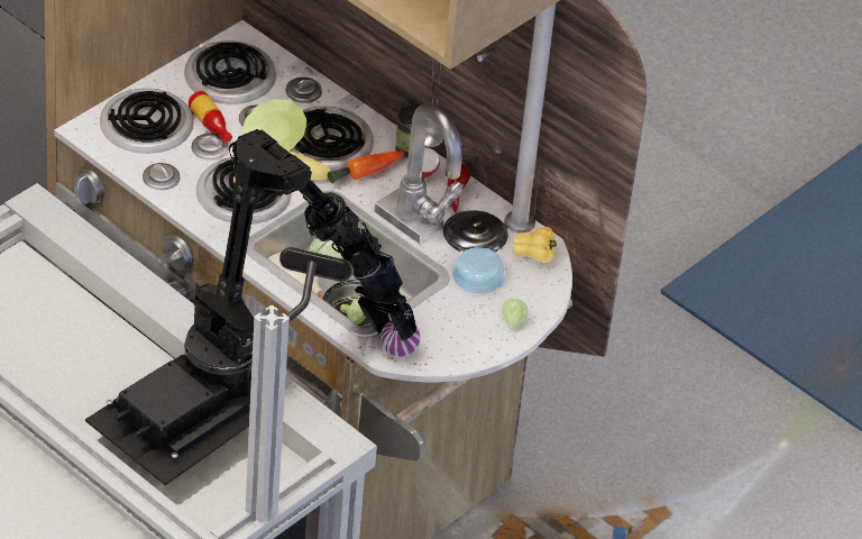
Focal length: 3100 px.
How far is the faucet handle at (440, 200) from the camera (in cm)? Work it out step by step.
True size ~ 6.4 cm
Edge pixels: (427, 218), (453, 183)
Apparent size = sqrt((453 - 427)**2 + (218 - 183)**2) = 44 px
Depth = focal length * true size / apparent size = 3100 * 6.4 / 44 = 450.9 cm
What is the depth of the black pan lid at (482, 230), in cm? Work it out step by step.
True size ~ 9.3 cm
Edge pixels: (443, 232), (507, 229)
Apparent size = sqrt((507 - 443)**2 + (232 - 229)**2) = 64 px
Depth = focal length * true size / apparent size = 3100 * 9.3 / 64 = 450.5 cm
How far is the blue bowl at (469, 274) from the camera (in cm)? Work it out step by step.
True size ~ 7.5 cm
Edge pixels: (452, 270), (504, 270)
Apparent size = 504 - 452 = 52 px
Depth = focal length * true size / apparent size = 3100 * 7.5 / 52 = 447.1 cm
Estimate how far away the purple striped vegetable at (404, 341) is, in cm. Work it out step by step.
True size ~ 5.4 cm
Edge pixels: (380, 335), (418, 345)
Apparent size = sqrt((418 - 380)**2 + (345 - 335)**2) = 39 px
Depth = focal length * true size / apparent size = 3100 * 5.4 / 39 = 429.2 cm
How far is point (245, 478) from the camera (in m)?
4.143
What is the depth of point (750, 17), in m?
5.800
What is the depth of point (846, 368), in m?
5.133
